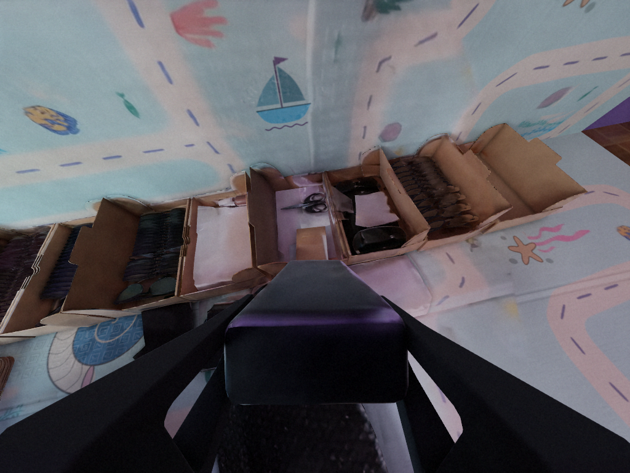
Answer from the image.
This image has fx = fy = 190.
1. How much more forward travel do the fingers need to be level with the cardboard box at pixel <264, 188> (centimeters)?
~40.6 centimeters.
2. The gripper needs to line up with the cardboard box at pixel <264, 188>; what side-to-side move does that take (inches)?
5.3 inches left.
